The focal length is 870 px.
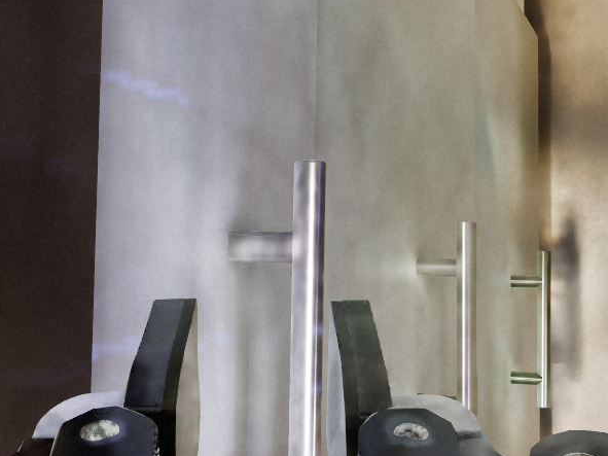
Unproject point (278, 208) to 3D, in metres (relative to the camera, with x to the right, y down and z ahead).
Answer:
(-0.010, -0.007, 0.322)

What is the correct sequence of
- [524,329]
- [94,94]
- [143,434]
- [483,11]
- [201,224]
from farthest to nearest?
[524,329] > [483,11] > [201,224] > [94,94] > [143,434]

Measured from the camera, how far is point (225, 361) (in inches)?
11.14

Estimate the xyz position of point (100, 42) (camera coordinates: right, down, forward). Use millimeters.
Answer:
(-49, -44, 207)

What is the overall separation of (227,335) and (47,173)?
0.365 feet

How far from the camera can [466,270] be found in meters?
0.48

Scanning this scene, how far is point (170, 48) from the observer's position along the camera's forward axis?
0.25m

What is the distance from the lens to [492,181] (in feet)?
2.28

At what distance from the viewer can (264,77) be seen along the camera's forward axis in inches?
12.28

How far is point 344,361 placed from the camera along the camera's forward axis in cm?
12.6

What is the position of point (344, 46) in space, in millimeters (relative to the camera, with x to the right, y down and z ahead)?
(18, -82, 396)

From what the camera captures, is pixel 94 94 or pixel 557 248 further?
pixel 557 248

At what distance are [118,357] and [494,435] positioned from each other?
51.8 cm

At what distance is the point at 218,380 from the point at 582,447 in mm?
188

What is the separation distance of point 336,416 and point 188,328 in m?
0.03

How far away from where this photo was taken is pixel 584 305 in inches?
39.19

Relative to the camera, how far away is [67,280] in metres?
0.19

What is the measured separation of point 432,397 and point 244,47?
0.650 feet

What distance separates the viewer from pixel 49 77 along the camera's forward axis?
0.19 meters

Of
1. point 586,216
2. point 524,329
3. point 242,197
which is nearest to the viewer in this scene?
point 242,197

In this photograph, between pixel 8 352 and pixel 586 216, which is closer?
pixel 8 352

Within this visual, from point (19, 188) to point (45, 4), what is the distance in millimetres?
42
